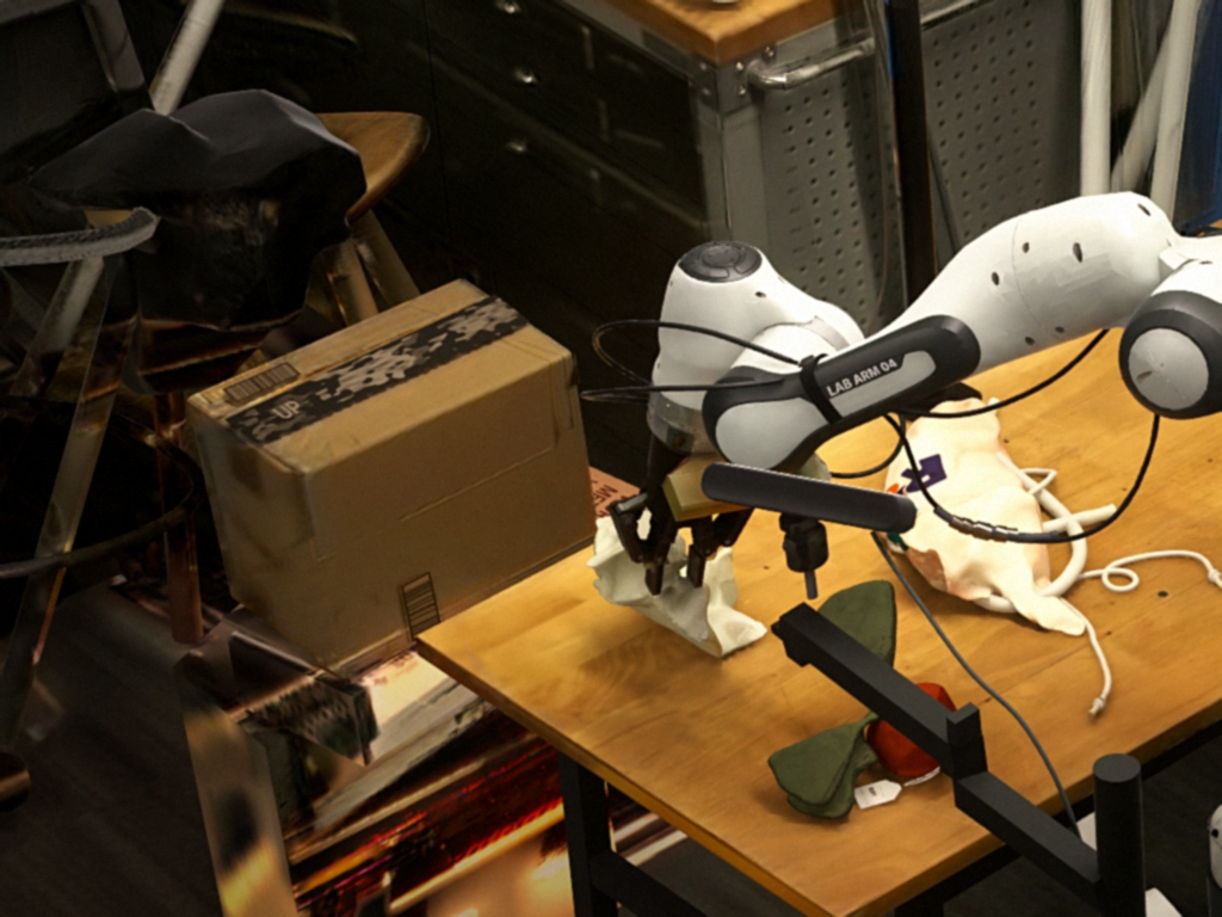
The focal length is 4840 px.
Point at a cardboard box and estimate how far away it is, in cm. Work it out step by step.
Position in the image: (475, 426)
Opposite edges: (222, 557), (578, 401)
Size in the image = √((578 - 222)² + (557 - 401)²) = 389 px
Physical size ≈ 40.8 cm
Depth = focal length · physical size / size in the image = 4840 · 40.8 / 389 = 507.6 cm
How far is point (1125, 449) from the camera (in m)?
4.58
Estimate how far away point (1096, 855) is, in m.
3.51
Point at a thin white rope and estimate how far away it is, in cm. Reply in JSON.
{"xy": [1114, 570], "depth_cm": 440.3}
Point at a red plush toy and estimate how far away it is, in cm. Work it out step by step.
Position in the image: (800, 767)
Opposite edges: (838, 727), (872, 805)
Size in the image = √((872 - 838)² + (805 - 727)²) = 85 px
Physical size ≈ 7.3 cm
Depth = focal length · physical size / size in the image = 4840 · 7.3 / 85 = 415.7 cm
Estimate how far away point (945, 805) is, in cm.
413.8
